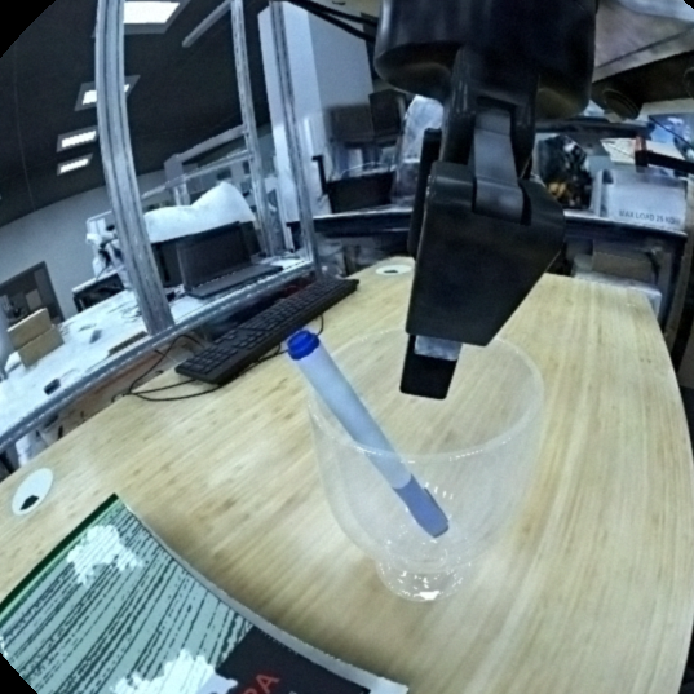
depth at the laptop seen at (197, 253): 107.4 centimetres
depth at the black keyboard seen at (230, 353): 50.0 centimetres
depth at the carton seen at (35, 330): 82.2 centimetres
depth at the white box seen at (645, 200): 64.3 centimetres
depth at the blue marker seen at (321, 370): 9.6 centimetres
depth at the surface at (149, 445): 35.5 centimetres
